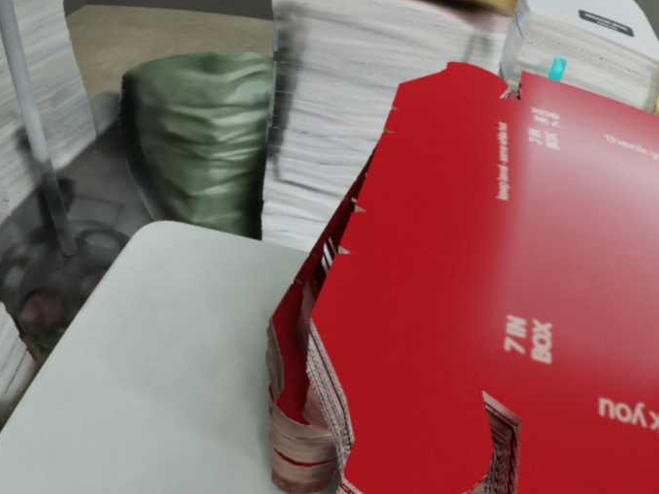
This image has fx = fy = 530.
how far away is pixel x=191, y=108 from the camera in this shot About 44.4 inches
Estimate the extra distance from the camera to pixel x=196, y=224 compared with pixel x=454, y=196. About 45.5 inches
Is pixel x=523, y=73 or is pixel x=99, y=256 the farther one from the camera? Pixel x=99, y=256
